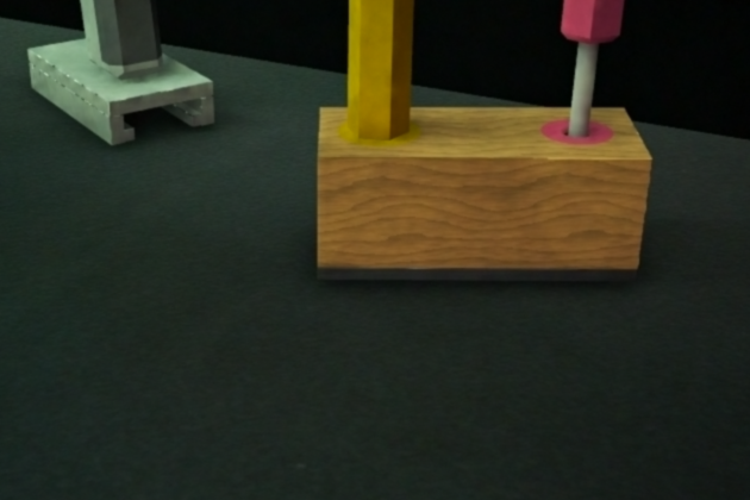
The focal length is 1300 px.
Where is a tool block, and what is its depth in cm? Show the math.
Pixel: (405, 226)
Edges: (318, 192), (647, 195)
Size in pixels = sqrt((647 - 318)**2 + (195 - 192)**2) = 329 px
True size ~ 11.6 cm
Depth = focal length * true size / size in pixels = 1300 * 11.6 / 329 = 45.8 cm
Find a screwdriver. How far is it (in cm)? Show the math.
Pixel: (391, 55)
Edges: (348, 61), (411, 62)
Size in pixels = sqrt((411 - 348)**2 + (62 - 61)**2) = 63 px
True size ~ 2.2 cm
Depth = focal length * true size / size in pixels = 1300 * 2.2 / 63 = 45.4 cm
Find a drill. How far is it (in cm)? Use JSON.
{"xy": [72, 77], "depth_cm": 61.8}
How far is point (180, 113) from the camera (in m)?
0.623
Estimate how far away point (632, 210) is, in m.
0.458
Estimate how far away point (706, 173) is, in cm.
56.2
